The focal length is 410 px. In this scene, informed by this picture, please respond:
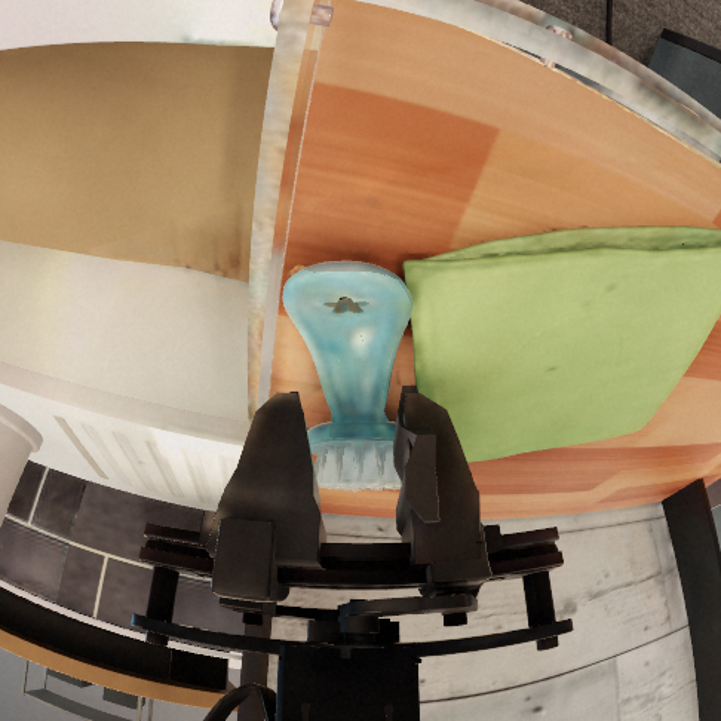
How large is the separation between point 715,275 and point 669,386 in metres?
0.058

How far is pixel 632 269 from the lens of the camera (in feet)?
0.271

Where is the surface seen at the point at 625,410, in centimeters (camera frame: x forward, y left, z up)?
(13.8, -10.3, -2.2)

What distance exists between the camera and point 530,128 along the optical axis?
0.209 feet

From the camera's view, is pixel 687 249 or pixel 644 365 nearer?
pixel 687 249

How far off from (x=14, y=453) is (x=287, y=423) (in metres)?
0.190

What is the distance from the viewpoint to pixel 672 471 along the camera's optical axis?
0.223m

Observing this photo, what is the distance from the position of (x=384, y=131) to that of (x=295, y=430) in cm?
6.6

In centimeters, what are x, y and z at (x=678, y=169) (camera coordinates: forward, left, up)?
(6.6, -7.2, 4.0)

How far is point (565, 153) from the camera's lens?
2.64 inches

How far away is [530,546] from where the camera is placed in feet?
0.281

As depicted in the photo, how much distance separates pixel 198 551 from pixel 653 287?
13.0 cm

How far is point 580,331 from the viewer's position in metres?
0.101

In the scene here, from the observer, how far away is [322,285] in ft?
0.255

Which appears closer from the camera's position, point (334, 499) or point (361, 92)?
point (361, 92)

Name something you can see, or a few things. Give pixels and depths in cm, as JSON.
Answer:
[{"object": "light blue brush", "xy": [333, 333], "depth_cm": 10.1}, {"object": "green cloth", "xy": [525, 312], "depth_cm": 9.6}]

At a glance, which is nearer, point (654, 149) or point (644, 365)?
point (654, 149)

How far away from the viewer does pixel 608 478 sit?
21.4 centimetres
